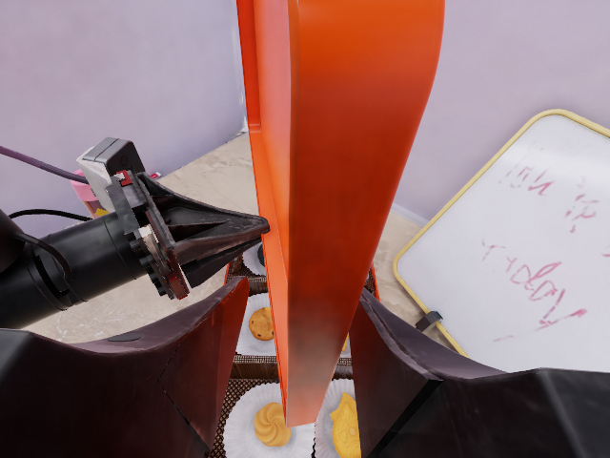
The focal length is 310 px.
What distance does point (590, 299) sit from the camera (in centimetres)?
31.1

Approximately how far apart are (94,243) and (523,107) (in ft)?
1.614

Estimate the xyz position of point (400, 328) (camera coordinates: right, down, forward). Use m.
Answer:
(0.029, 0.030, 0.092)

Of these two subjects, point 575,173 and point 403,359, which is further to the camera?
point 575,173

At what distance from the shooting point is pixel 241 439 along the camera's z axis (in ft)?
1.067

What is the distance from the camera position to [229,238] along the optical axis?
0.243m

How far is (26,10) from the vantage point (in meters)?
0.395

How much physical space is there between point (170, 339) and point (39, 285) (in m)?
0.197

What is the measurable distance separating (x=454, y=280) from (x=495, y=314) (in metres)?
0.059

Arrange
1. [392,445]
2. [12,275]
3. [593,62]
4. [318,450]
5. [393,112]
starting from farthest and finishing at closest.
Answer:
[593,62] > [318,450] > [12,275] > [392,445] > [393,112]

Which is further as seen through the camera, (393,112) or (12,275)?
(12,275)

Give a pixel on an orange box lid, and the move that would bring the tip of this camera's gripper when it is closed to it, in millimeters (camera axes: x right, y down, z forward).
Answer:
[335,55], offset (6, -38, -113)

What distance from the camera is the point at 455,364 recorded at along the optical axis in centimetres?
6.6

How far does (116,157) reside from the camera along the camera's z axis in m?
0.279

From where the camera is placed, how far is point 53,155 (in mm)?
497

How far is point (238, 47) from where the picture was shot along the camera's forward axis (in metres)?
0.652

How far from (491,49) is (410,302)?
0.347 meters

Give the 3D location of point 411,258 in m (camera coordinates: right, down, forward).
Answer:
(0.153, 0.042, 0.443)
